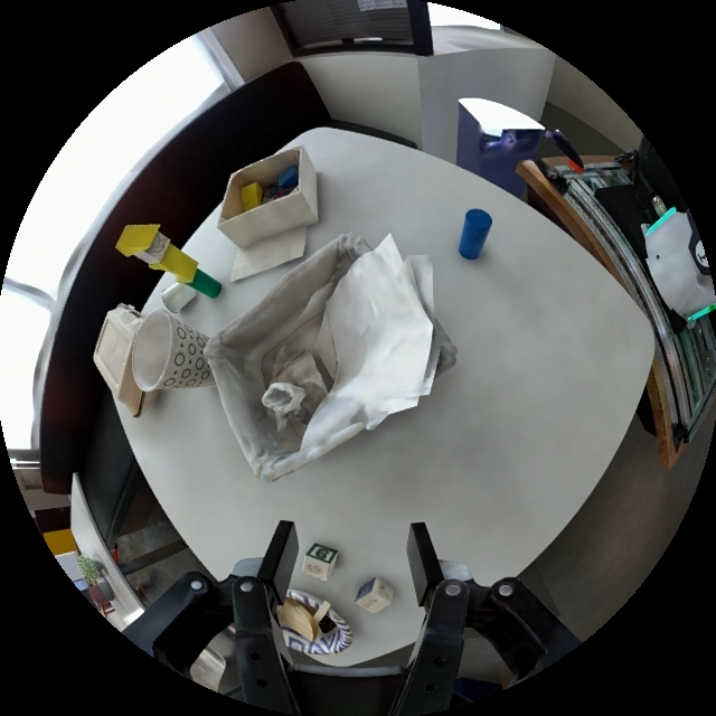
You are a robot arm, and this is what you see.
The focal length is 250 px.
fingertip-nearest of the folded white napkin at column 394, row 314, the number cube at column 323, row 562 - the folded white napkin
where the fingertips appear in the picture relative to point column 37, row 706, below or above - above
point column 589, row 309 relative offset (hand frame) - right: 29.3 centimeters, then up: 13.8 centimeters, then forward: 12.5 centimeters
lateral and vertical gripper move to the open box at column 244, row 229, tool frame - left: 15.6 centimeters, then up: 24.9 centimeters
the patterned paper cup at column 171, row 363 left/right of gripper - left
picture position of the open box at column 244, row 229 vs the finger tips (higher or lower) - higher
